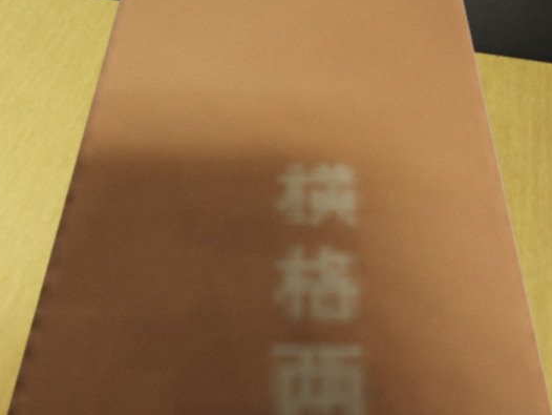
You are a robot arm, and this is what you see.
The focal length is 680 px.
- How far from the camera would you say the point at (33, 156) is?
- Depth: 29 centimetres.
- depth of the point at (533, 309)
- The camera is 24 centimetres from the point at (533, 309).
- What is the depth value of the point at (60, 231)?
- About 6 centimetres from the camera.
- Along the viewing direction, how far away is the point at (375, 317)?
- 6 centimetres from the camera.
